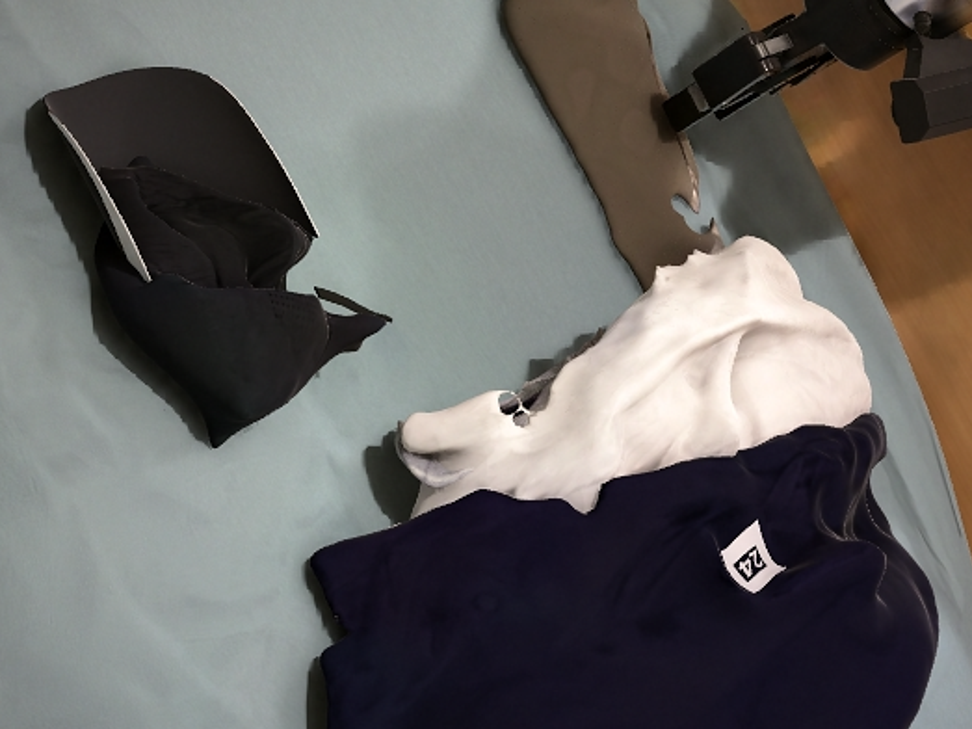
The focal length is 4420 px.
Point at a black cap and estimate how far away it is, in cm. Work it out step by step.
Pixel: (181, 235)
Edges: (88, 82), (301, 388)
Span in the image = sqrt((301 - 88)**2 + (388 - 82)**2) = 373 px
Physical span ~ 21.5 cm
Depth = focal length * physical span / span in the image = 4420 * 21.5 / 373 = 254.8 cm
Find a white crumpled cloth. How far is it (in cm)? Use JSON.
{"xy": [651, 398], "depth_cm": 245.8}
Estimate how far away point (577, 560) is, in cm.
241.1
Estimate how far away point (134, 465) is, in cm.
231.8
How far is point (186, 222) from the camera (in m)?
2.39
